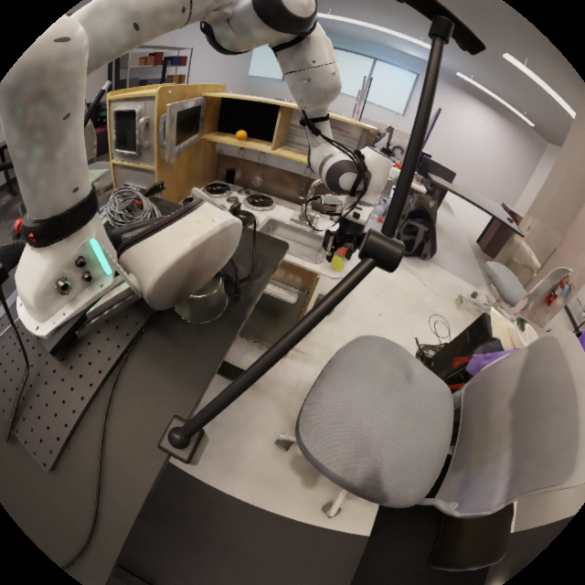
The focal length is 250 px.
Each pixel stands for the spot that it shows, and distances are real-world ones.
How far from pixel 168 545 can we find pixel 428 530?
42.66 inches

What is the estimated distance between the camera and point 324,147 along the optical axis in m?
0.54

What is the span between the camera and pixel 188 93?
59.0cm

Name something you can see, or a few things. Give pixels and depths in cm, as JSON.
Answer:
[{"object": "white rounded block", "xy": [159, 261], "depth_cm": 25.3}, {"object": "grey metallic cylinder", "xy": [196, 308], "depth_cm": 36.2}, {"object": "microwave door", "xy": [185, 129], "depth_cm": 60.2}, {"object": "chair", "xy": [359, 413], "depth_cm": 57.9}]

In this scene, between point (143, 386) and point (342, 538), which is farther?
point (342, 538)

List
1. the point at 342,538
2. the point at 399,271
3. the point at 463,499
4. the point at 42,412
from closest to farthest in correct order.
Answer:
1. the point at 42,412
2. the point at 463,499
3. the point at 342,538
4. the point at 399,271

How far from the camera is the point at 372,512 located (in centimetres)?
70.2

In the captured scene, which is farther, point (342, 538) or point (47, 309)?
point (342, 538)

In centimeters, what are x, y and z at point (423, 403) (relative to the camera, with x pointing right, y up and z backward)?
(39.6, -33.5, -62.6)

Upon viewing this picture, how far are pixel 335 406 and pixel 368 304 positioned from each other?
1.03 m

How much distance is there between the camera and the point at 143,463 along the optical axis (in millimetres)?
222

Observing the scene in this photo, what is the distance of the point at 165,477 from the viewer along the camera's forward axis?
2.171ft

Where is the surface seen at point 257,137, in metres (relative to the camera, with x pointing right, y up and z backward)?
(-0.140, 0.616, -0.849)

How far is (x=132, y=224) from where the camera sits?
0.42 metres

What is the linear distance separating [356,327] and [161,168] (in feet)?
4.02

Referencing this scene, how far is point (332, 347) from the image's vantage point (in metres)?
1.25

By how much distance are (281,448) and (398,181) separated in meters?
0.96

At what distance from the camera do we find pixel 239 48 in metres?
0.27
